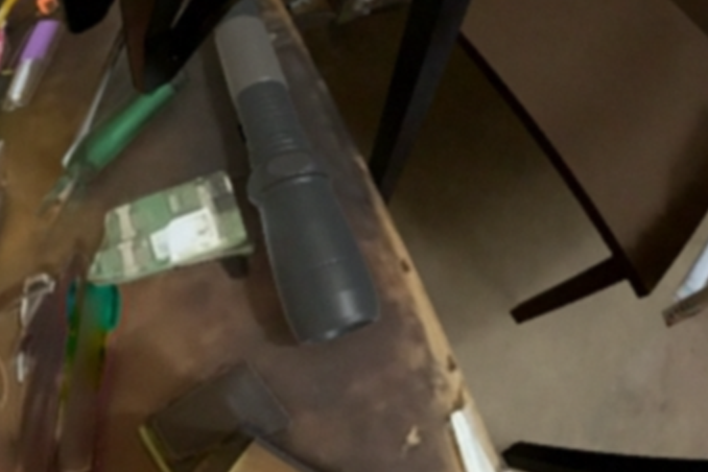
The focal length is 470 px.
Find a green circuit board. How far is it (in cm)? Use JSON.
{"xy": [163, 216], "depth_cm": 21.0}
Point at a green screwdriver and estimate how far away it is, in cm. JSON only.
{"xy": [105, 132], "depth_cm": 22.3}
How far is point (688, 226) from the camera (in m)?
0.527
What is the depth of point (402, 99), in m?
0.592
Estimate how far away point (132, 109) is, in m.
0.229
